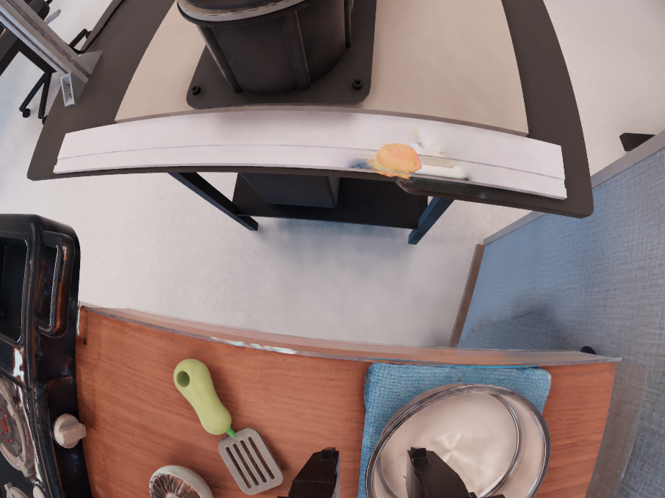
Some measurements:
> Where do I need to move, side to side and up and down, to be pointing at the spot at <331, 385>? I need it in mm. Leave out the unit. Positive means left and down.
23, -33
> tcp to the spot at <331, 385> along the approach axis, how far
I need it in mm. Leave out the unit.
37
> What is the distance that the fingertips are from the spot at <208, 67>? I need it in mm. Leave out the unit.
263
